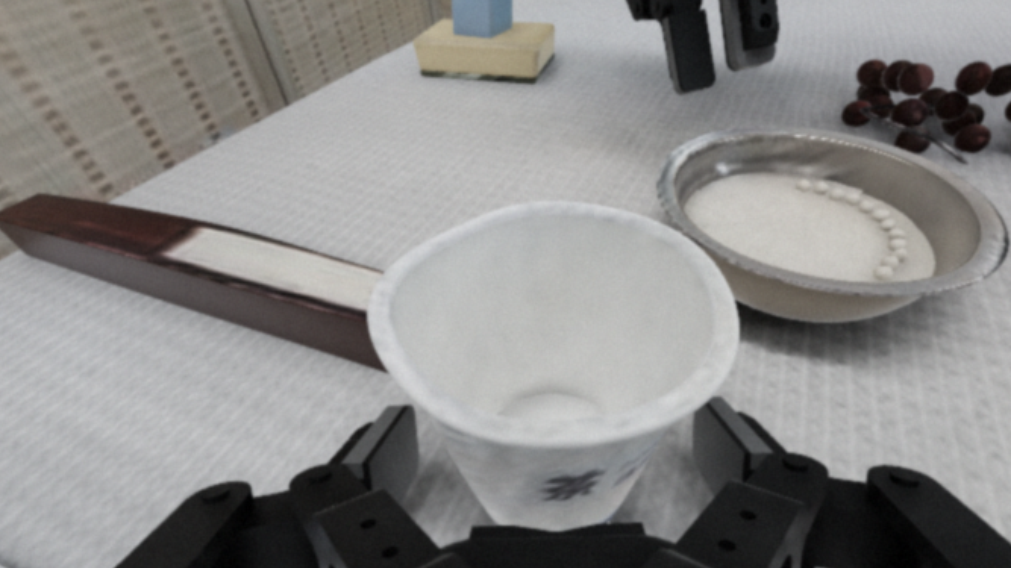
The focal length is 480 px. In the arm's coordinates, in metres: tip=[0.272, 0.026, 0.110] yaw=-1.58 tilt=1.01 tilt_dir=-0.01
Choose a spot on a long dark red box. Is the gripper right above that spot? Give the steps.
Long dark red box: at (118, 249)
Spot straight below the gripper: (554, 444)
Error right in the image ≈ -0.190 m
Error up in the image ≈ 0.087 m
Image right, in the arm's axes = (cos(yaw), sin(yaw)) = (cos(-1.58), sin(-1.58)) = (-0.009, -1.000)
Image up, in the arm's axes = (-sin(yaw), cos(yaw)) = (1.000, -0.009)
Move = error right × image right + error up × image up = -0.190 × (-0.009, -1.000) + 0.087 × (1.000, -0.009) = (0.089, 0.189) m
Target = tip + move = (0.272, 0.026) + (0.089, 0.189) = (0.361, 0.215) m
Distance to move = √(0.089² + 0.189²) = 0.209 m
Lined up (within 0.02 m)? 0.209 ≥ 0.02, so no
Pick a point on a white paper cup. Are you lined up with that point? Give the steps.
White paper cup: at (541, 402)
Spot straight below the gripper: (554, 444)
Error right in the image ≈ -0.005 m
Error up in the image ≈ 0.018 m
Image right, in the arm's axes = (cos(yaw), sin(yaw)) = (cos(-1.58), sin(-1.58)) = (-0.009, -1.000)
Image up, in the arm's axes = (-sin(yaw), cos(yaw)) = (1.000, -0.009)
Move = error right × image right + error up × image up = -0.005 × (-0.009, -1.000) + 0.018 × (1.000, -0.009) = (0.018, 0.005) m
Target = tip + move = (0.272, 0.026) + (0.018, 0.005) = (0.290, 0.031) m
Distance to move = √(0.018² + 0.005²) = 0.019 m
Lined up (within 0.02 m)? 0.019 < 0.02, so yes
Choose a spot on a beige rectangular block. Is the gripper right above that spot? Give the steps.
Beige rectangular block: at (523, 56)
Spot straight below the gripper: (554, 444)
Error right in the image ≈ -0.017 m
Error up in the image ≈ 0.358 m
Image right, in the arm's axes = (cos(yaw), sin(yaw)) = (cos(-1.58), sin(-1.58)) = (-0.009, -1.000)
Image up, in the arm's axes = (-sin(yaw), cos(yaw)) = (1.000, -0.009)
Move = error right × image right + error up × image up = -0.017 × (-0.009, -1.000) + 0.358 × (1.000, -0.009) = (0.358, 0.014) m
Target = tip + move = (0.272, 0.026) + (0.358, 0.014) = (0.630, 0.040) m
Distance to move = √(0.358² + 0.014²) = 0.358 m
Lined up (within 0.02 m)? 0.358 ≥ 0.02, so no
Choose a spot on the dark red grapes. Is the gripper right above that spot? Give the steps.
Dark red grapes: at (972, 79)
Spot straight below the gripper: (554, 444)
Error right in the image ≈ 0.266 m
Error up in the image ≈ 0.232 m
Image right, in the arm's axes = (cos(yaw), sin(yaw)) = (cos(-1.58), sin(-1.58)) = (-0.009, -1.000)
Image up, in the arm's axes = (-sin(yaw), cos(yaw)) = (1.000, -0.009)
Move = error right × image right + error up × image up = 0.266 × (-0.009, -1.000) + 0.232 × (1.000, -0.009) = (0.230, -0.268) m
Target = tip + move = (0.272, 0.026) + (0.230, -0.268) = (0.502, -0.242) m
Distance to move = √(0.230² + (-0.268)²) = 0.353 m
Lined up (within 0.02 m)? 0.353 ≥ 0.02, so no
